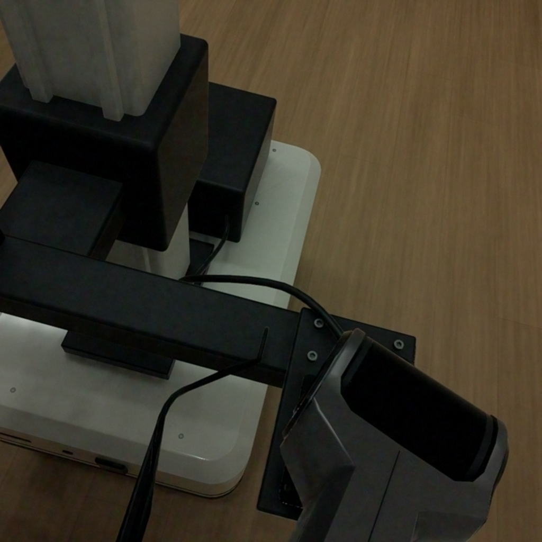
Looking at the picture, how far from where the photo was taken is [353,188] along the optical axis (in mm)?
1644

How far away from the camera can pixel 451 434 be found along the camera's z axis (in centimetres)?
24.3

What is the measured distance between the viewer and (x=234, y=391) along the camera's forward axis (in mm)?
850

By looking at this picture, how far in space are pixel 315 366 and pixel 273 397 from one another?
2.876ft

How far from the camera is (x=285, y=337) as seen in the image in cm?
45.2

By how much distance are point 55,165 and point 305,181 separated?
652 mm

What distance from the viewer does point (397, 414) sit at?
0.805 ft

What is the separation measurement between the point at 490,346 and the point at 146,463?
4.388 feet

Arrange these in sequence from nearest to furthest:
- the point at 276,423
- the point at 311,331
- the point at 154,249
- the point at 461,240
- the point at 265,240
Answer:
the point at 276,423 < the point at 311,331 < the point at 154,249 < the point at 265,240 < the point at 461,240

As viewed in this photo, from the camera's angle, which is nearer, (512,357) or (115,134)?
(115,134)

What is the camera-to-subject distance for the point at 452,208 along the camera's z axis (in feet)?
5.40

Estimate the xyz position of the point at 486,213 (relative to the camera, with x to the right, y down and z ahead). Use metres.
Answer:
(0.690, -0.184, 1.653)

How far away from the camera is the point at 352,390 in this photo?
0.25 meters

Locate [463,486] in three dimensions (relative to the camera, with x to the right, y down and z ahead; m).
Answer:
(0.085, 0.095, 0.227)

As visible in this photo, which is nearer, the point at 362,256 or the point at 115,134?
the point at 115,134

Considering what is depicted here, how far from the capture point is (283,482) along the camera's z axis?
0.36m

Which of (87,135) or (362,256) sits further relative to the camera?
(362,256)

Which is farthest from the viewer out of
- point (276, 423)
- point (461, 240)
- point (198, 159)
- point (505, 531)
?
point (461, 240)

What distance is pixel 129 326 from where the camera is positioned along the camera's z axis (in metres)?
0.44

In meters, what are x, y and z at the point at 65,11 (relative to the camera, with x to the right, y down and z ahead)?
(-0.163, -0.206, 0.409)

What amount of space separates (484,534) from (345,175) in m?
1.06

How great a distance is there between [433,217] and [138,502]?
1.51 m

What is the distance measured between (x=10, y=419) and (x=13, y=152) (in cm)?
47.3
